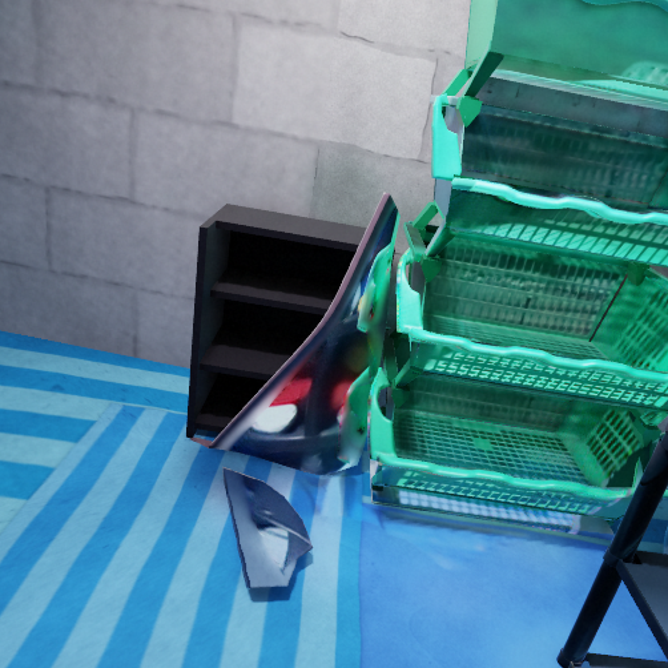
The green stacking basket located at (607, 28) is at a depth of 66.0 cm.
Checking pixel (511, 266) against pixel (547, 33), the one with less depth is pixel (547, 33).
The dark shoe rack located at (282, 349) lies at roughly 115.9 cm from the camera.
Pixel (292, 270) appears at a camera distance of 116.9 cm.
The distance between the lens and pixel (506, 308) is 115.7 cm.
